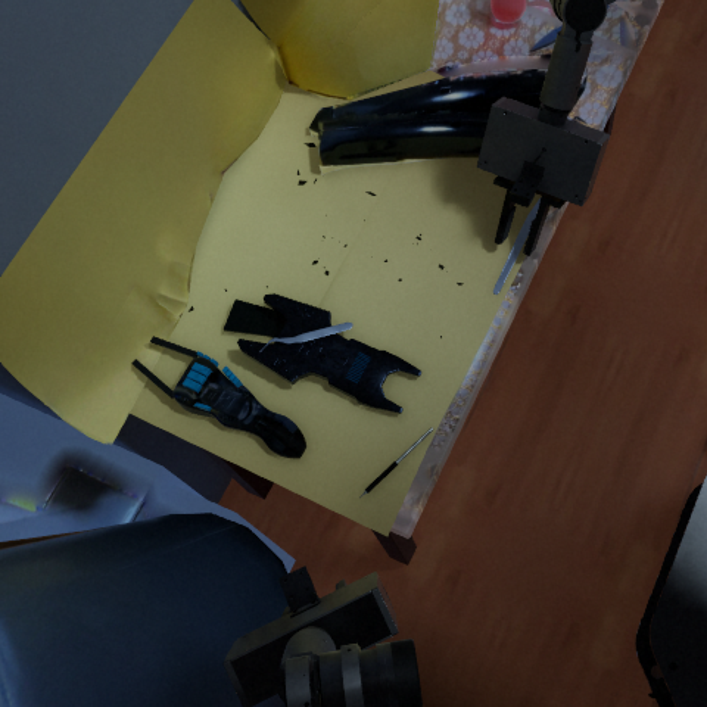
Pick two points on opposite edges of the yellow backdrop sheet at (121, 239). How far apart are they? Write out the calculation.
Physical size ≈ 55.7 cm
Edges: (37, 397), (242, 13)
Size in pixels = √((242 - 37)² + (397 - 13)²) = 435 px
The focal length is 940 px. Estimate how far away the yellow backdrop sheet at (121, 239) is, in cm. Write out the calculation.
Depth = focal length × physical size / size in pixels = 940 × 55.7 / 435 = 120.4 cm
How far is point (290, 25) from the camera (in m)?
1.325
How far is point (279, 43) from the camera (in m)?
1.314
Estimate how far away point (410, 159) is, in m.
1.294
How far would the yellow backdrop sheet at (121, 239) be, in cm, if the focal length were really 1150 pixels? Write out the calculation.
Depth = focal length × physical size / size in pixels = 1150 × 55.7 / 435 = 147.3 cm
